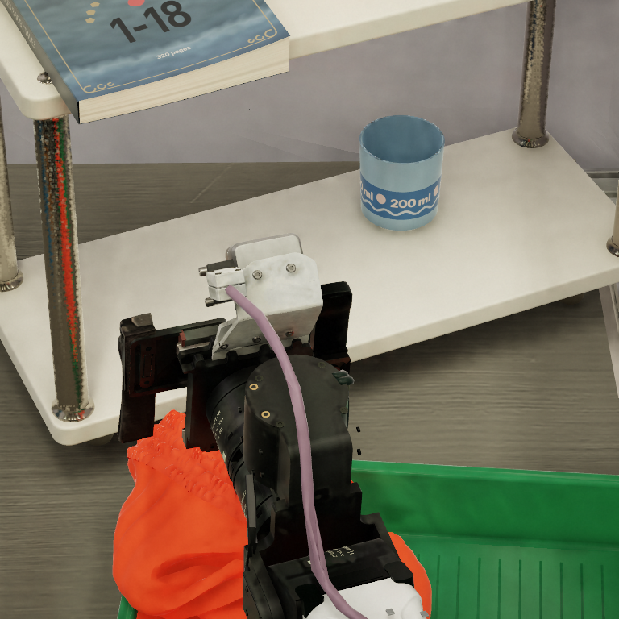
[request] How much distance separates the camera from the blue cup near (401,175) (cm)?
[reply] 174
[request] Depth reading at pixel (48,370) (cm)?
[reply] 165
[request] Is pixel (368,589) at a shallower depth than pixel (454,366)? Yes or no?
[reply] yes
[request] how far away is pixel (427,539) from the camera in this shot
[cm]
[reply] 160
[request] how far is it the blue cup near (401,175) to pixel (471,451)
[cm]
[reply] 22
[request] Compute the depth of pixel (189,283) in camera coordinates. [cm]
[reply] 173
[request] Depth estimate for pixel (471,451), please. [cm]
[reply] 168
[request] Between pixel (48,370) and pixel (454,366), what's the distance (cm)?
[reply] 32
